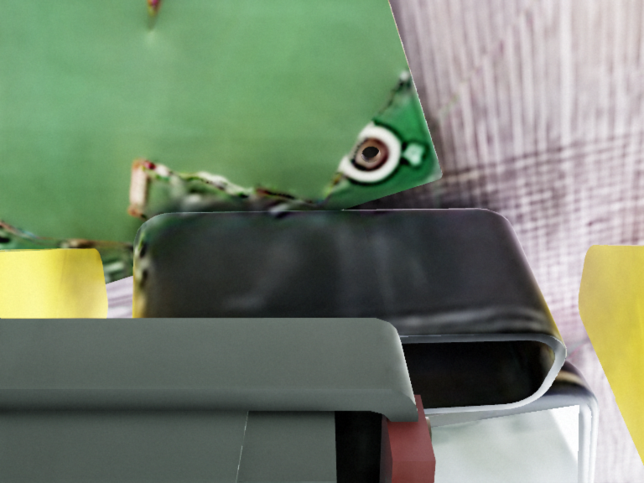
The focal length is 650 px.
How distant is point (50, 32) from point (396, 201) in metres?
0.07

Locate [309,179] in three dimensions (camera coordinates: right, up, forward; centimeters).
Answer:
(-0.2, 1.1, 11.7)

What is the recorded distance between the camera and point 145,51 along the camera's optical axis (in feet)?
0.33

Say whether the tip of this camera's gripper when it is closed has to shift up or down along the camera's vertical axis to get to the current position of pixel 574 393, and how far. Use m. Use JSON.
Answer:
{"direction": "down", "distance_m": 0.024}

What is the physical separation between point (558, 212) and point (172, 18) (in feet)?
0.26

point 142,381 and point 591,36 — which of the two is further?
point 591,36

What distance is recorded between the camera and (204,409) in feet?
0.12

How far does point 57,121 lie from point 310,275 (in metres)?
0.05

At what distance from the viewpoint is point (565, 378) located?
0.14 meters

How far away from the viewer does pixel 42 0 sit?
9.7 centimetres

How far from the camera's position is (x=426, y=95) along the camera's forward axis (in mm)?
111

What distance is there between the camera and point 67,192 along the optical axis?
0.386 ft

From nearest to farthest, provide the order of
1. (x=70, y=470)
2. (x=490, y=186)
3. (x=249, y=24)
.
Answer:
1. (x=70, y=470)
2. (x=249, y=24)
3. (x=490, y=186)

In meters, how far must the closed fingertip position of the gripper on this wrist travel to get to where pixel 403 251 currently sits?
0.02

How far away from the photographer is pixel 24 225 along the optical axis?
0.12m

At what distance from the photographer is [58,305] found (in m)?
0.11

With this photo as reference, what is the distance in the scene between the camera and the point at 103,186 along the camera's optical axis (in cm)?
11.7

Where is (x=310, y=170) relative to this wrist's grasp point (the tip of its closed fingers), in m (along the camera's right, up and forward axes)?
(-0.007, 0.021, -0.014)

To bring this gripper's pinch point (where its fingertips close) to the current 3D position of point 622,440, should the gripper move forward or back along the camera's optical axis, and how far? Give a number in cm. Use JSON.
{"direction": "forward", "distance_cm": 4.3}

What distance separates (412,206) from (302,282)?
29mm

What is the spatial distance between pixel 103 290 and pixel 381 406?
0.10 metres

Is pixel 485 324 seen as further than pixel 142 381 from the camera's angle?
Yes

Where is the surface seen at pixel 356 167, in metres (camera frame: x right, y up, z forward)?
(0.006, 0.013, 0.115)

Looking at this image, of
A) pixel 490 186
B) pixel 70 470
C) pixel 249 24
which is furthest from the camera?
pixel 490 186

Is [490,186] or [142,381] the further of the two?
[490,186]

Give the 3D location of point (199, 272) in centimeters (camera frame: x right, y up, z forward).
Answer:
(-2.1, -0.5, 11.1)

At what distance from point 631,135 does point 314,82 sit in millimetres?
57
